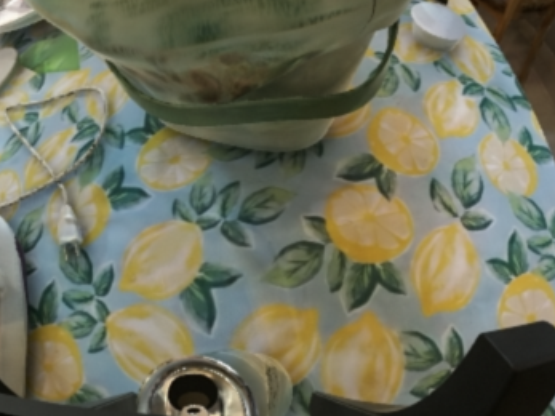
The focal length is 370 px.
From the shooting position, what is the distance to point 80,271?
0.308 m

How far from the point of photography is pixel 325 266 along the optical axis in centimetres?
30.5

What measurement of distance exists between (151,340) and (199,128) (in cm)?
19.4

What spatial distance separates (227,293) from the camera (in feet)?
0.979

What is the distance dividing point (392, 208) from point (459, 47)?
0.260 metres

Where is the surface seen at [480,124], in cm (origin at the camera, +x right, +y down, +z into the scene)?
(22.7, -9.3, 35.8)

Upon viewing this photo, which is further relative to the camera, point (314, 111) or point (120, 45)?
point (314, 111)

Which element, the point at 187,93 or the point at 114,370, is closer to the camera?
the point at 187,93

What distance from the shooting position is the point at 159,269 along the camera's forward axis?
1.009 feet

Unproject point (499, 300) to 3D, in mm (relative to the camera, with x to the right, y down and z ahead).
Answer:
(205, 81, 286)

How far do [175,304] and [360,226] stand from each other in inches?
6.87

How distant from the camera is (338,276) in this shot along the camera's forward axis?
30.2 centimetres

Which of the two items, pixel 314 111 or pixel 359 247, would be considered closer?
pixel 314 111

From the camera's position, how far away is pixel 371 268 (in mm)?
303

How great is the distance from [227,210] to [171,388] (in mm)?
206

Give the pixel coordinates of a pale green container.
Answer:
[135,13]

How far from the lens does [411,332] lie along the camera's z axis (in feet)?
0.919

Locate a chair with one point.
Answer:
(523, 7)

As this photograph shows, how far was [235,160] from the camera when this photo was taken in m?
0.347

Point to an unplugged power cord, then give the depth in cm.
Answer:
(69, 237), 30.3 cm
